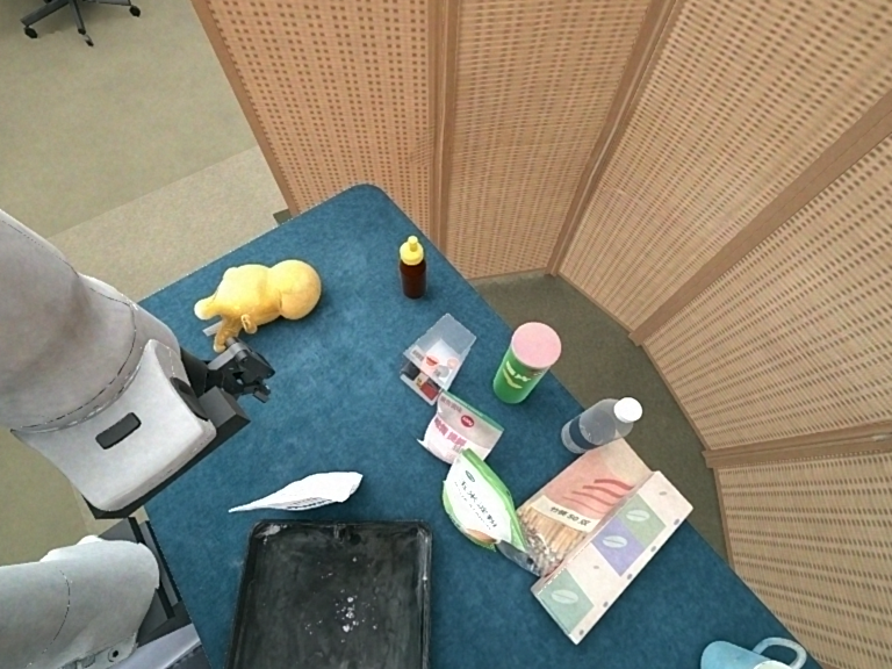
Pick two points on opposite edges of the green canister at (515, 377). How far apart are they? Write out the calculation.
True span ~ 6.3 cm
Edge pixels: (499, 368), (533, 387)
Span in pixels = sqrt((533 - 499)**2 + (387 - 368)**2) = 39 px
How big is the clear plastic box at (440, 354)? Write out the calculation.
True span ~ 15.2 cm
Edge pixels: (411, 387), (464, 327)
Span in pixels = sqrt((464 - 411)**2 + (387 - 327)**2) = 80 px
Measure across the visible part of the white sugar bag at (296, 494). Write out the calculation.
True span ~ 18.4 cm
Edge pixels: (228, 511), (359, 480)
Span in pixels = sqrt((359 - 228)**2 + (511 - 480)**2) = 135 px
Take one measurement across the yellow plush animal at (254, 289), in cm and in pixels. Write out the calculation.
True span ~ 11.2 cm
Edge pixels: (244, 266), (268, 321)
Span in pixels = sqrt((268 - 244)**2 + (321 - 266)**2) = 60 px
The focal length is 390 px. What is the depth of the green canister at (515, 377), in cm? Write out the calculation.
Distance from the camera = focal length * true span / span in pixels = 390 * 6.3 / 39 = 63.0 cm
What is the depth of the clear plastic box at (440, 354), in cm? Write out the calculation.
Distance from the camera = focal length * true span / span in pixels = 390 * 15.2 / 80 = 74.1 cm
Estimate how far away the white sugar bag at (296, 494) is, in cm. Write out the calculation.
Distance from the camera = focal length * true span / span in pixels = 390 * 18.4 / 135 = 53.2 cm
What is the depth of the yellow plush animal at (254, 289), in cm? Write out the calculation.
Distance from the camera = focal length * true span / span in pixels = 390 * 11.2 / 60 = 72.8 cm
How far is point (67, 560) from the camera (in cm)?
50.1
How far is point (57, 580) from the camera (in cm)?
45.8
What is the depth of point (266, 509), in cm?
64.4
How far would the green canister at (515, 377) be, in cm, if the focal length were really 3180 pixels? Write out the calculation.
Distance from the camera = focal length * true span / span in pixels = 3180 * 6.3 / 39 = 513.7 cm
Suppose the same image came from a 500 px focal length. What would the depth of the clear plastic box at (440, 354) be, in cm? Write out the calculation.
Distance from the camera = focal length * true span / span in pixels = 500 * 15.2 / 80 = 95.0 cm
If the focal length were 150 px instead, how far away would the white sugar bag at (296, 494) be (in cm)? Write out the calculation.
Distance from the camera = focal length * true span / span in pixels = 150 * 18.4 / 135 = 20.4 cm
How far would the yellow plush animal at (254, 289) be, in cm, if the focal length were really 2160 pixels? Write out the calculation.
Distance from the camera = focal length * true span / span in pixels = 2160 * 11.2 / 60 = 403.2 cm
